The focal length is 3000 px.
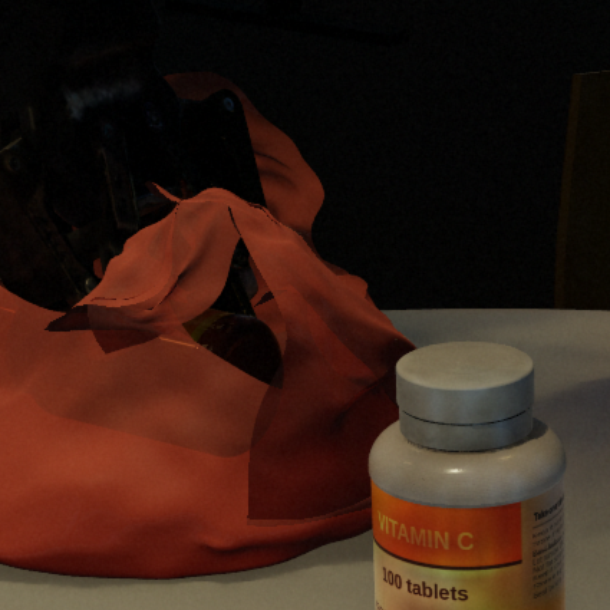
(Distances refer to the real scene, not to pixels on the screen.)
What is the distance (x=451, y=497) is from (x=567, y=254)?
1.168 m

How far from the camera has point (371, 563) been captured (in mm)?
966

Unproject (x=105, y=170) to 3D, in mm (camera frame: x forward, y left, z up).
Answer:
(1030, 68, 46)

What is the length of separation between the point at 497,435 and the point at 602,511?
0.538 ft

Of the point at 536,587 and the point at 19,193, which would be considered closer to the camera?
the point at 536,587

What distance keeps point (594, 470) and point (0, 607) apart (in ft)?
0.717

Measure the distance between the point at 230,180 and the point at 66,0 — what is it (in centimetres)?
10.5

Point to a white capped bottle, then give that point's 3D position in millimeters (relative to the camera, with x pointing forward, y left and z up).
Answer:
(448, 594), at (850, -41, -82)

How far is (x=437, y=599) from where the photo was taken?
85.2 centimetres

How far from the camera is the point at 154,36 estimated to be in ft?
3.454

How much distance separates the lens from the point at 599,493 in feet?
3.328

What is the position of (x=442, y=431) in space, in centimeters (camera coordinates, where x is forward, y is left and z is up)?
(84.4, -3.9, -3.6)

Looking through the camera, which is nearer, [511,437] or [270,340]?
[511,437]

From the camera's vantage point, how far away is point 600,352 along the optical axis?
45.11 inches

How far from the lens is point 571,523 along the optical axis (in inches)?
39.01

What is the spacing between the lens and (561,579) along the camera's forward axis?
0.868 meters

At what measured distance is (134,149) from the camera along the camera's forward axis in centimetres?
105.4

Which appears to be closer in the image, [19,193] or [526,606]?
[526,606]
